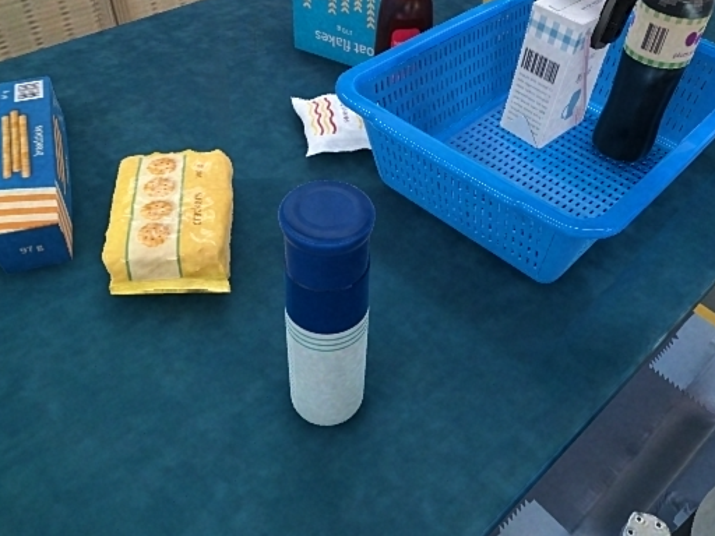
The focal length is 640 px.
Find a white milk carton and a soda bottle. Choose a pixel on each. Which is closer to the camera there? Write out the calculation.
White milk carton: at (555, 70), depth: about 46.1 cm
Soda bottle: at (645, 50), depth: about 57.5 cm
Compare the depths: 46.1 < 57.5
Answer: white milk carton
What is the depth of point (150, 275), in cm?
47.8
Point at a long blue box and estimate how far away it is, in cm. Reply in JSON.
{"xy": [37, 165], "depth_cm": 53.6}
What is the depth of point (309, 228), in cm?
31.3
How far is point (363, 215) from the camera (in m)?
0.32
